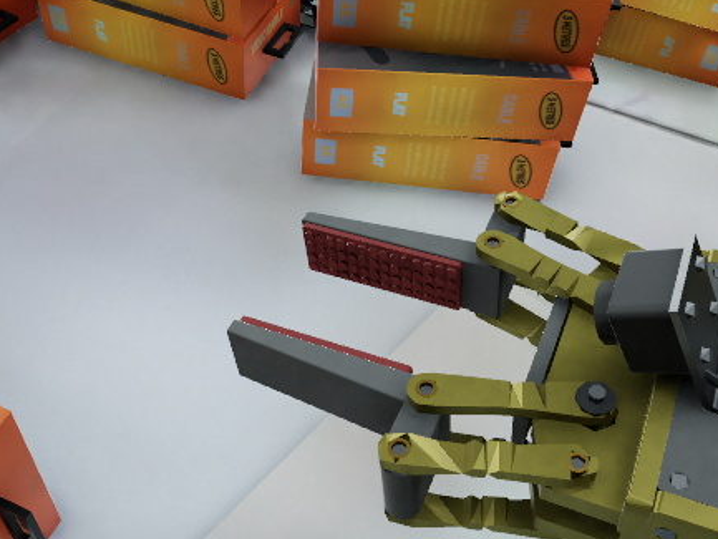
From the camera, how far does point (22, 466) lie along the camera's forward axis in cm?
34.0

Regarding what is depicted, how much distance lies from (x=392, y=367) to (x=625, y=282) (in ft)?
0.23

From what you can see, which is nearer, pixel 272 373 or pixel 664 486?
pixel 664 486

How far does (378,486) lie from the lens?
40.9 centimetres

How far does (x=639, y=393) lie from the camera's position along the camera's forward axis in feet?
0.75

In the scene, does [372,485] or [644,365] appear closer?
[644,365]

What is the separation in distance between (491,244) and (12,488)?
0.22 meters

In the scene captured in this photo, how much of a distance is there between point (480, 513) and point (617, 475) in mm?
42

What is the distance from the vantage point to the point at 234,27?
55.2cm

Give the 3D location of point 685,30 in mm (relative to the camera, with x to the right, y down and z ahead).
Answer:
(241, -176, 618)

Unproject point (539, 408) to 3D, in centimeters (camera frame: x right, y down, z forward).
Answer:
(4.7, 3.7, 22.1)

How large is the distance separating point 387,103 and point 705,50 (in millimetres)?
284

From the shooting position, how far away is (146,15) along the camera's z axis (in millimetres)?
569

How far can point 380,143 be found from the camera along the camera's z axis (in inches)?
20.54

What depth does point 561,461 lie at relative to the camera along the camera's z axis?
0.691 feet

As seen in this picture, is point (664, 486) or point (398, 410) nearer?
point (664, 486)

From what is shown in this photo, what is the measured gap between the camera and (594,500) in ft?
0.68
